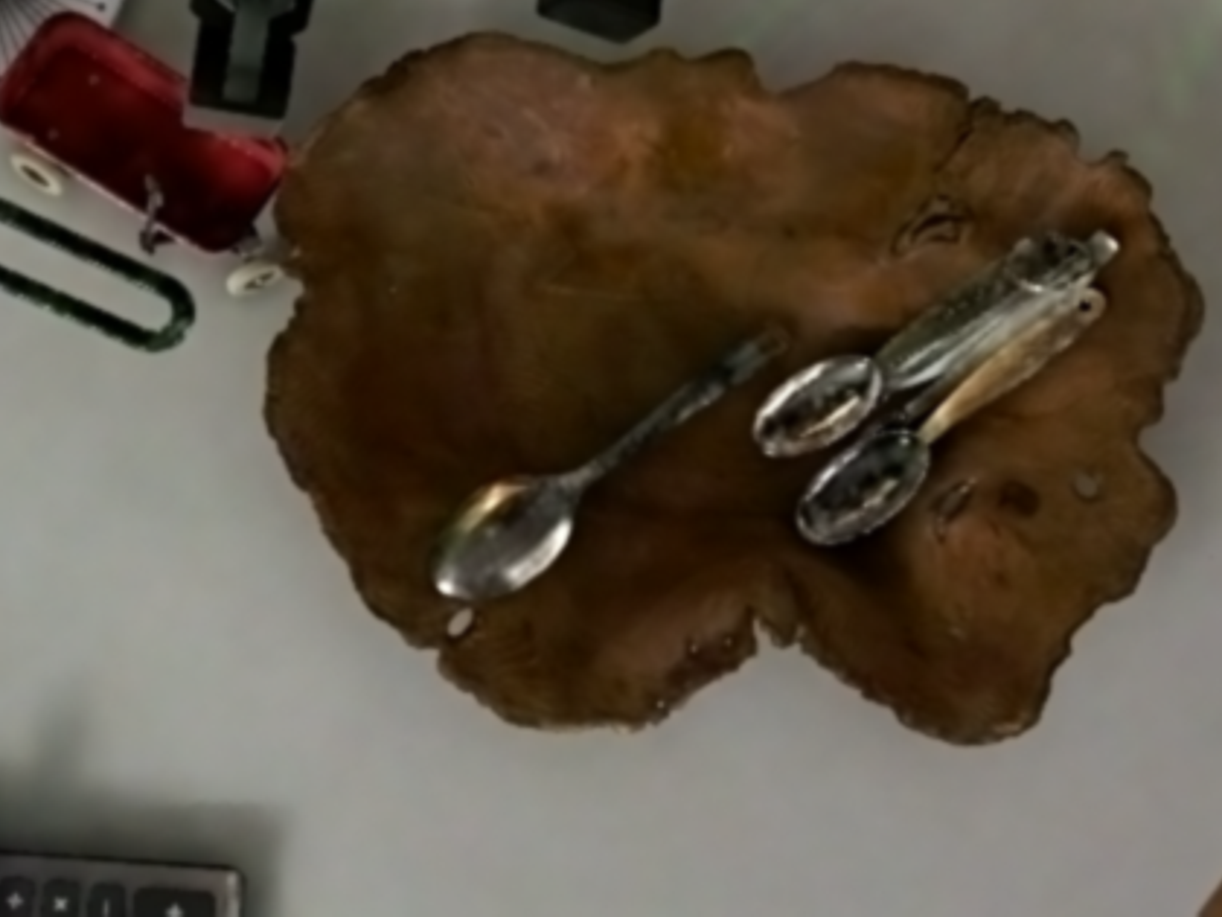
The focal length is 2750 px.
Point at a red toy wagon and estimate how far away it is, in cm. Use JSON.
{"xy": [114, 97], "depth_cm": 94.4}
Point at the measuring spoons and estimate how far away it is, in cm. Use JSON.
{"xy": [990, 344], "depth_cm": 92.8}
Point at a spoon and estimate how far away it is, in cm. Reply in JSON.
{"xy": [516, 537], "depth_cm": 86.6}
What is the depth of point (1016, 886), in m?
0.90
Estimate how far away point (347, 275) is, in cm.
91.2
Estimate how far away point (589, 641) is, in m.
0.88
